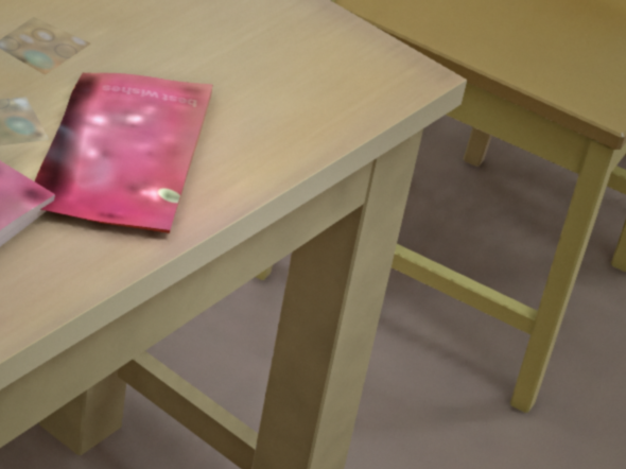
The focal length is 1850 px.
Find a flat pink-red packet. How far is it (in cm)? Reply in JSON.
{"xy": [97, 153], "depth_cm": 155.6}
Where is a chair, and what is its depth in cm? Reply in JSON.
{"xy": [482, 145], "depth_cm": 282.4}
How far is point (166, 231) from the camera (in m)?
1.492
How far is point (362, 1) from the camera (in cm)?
228.5
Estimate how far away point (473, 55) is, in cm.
222.5
